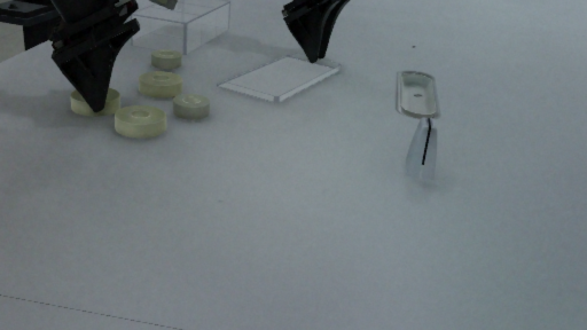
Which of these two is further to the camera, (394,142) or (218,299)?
(394,142)

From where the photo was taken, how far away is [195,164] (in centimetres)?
66.4

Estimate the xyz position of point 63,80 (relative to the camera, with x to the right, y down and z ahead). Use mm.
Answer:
(-318, -117, 852)

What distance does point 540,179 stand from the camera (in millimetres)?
717

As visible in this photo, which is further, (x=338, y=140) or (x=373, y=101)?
(x=373, y=101)

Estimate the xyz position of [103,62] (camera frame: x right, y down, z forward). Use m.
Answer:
(-0.217, -0.117, 0.704)

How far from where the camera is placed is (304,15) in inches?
39.16

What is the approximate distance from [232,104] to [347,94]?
0.611ft

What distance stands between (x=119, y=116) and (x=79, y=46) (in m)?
0.090

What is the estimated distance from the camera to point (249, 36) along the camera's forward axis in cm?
116.2

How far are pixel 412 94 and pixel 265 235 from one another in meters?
0.528

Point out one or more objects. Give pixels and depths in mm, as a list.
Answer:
- clear lid (295,77): 959 mm
- small tapered block (423,156): 679 mm
- yellow disc (171,86): 826 mm
- small yellow-green ring (156,59): 932 mm

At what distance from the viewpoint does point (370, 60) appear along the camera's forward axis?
109.6 cm

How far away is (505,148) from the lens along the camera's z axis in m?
0.790

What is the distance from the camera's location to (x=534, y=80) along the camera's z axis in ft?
3.548

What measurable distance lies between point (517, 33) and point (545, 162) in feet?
2.436

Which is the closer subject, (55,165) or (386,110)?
(55,165)

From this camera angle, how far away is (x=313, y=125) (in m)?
0.796
